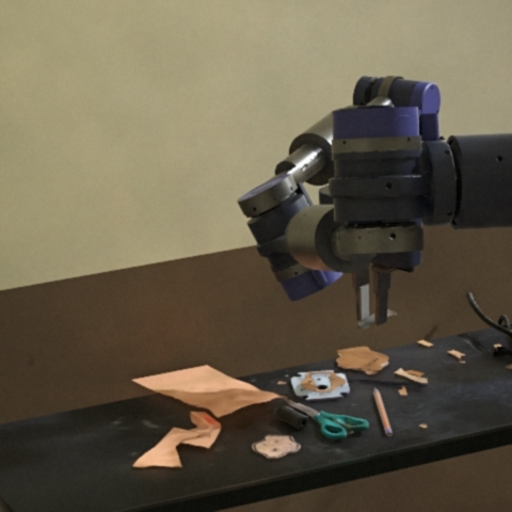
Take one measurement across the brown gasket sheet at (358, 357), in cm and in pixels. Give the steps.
True size: about 7.0 cm
Opposite edges: (340, 356), (388, 360)
Size in the image = sqrt((388 - 340)^2 + (360 - 356)^2) = 48 px
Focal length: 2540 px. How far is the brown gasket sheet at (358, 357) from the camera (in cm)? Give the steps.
Depth = focal length * true size / size in the image = 2540 * 7.0 / 48 = 370.4 cm
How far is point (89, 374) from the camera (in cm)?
360.9
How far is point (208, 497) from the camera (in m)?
3.247
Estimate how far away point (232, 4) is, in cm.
352.2
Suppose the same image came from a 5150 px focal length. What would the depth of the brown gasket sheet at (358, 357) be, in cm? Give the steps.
Depth = focal length * true size / size in the image = 5150 * 7.0 / 48 = 751.0 cm
